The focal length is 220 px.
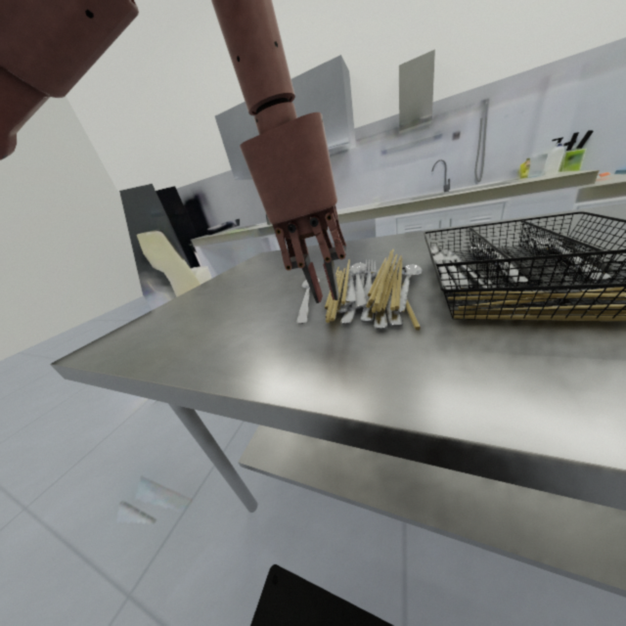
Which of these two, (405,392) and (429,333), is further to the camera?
(429,333)

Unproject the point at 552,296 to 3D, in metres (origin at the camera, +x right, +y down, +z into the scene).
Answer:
(0.278, -0.019, 0.251)

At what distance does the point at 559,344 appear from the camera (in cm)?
21.1

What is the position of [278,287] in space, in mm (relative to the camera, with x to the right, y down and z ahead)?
(-85, -63, 527)

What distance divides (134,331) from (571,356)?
0.674m

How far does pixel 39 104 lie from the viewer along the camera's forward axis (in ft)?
0.568

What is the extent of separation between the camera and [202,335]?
14.85 inches

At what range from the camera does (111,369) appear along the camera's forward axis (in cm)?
34.1

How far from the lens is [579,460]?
0.433 ft

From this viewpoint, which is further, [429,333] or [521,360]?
[429,333]

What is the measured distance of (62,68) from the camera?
0.156 metres

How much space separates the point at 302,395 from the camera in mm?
218

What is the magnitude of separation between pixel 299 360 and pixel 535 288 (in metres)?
0.254

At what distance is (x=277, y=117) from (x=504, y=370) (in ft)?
1.029

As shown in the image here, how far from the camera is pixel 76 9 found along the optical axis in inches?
5.41

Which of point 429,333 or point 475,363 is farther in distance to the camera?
point 429,333

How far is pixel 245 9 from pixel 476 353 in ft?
1.168
